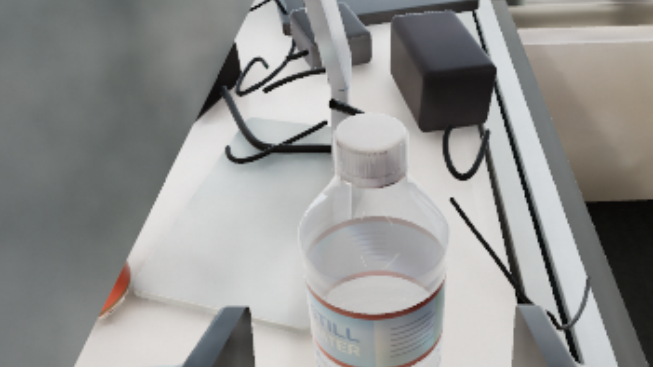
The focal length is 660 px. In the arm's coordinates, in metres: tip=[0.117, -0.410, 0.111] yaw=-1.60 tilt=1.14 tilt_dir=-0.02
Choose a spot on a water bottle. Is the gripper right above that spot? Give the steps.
Water bottle: pixel (391, 285)
Where the gripper would land: below the picture
Gap right in the picture ≈ 0.001 m
Gap up in the picture ≈ 0.067 m
Picture right, in the arm's axes = (cos(yaw), sin(yaw)) = (cos(-1.60), sin(-1.60)) = (-0.029, -1.000)
Picture up, in the arm's axes = (-sin(yaw), cos(yaw)) = (1.000, -0.029)
Move = gap right × picture right + gap up × picture up = 0.001 × (-0.029, -1.000) + 0.067 × (1.000, -0.029) = (0.067, -0.003) m
New position = tip + move = (0.117, -0.410) + (0.067, -0.003) = (0.184, -0.413) m
Length of the move = √(0.067² + (-0.003)²) = 0.067 m
Lined up (within 0.02 m)? 0.067 ≥ 0.02, so no
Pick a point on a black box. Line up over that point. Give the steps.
Black box: pixel (458, 88)
Where the gripper would land: below the picture
Gap right in the picture ≈ 0.054 m
Gap up in the picture ≈ 0.414 m
Picture right, in the arm's axes = (cos(yaw), sin(yaw)) = (cos(-1.60), sin(-1.60)) = (-0.029, -1.000)
Picture up, in the arm's axes = (-sin(yaw), cos(yaw)) = (1.000, -0.029)
Move = gap right × picture right + gap up × picture up = 0.054 × (-0.029, -1.000) + 0.414 × (1.000, -0.029) = (0.412, -0.066) m
New position = tip + move = (0.117, -0.410) + (0.412, -0.066) = (0.529, -0.476) m
Length of the move = √(0.412² + (-0.066)²) = 0.417 m
Lined up already (within 0.02 m)? 0.417 ≥ 0.02, so no
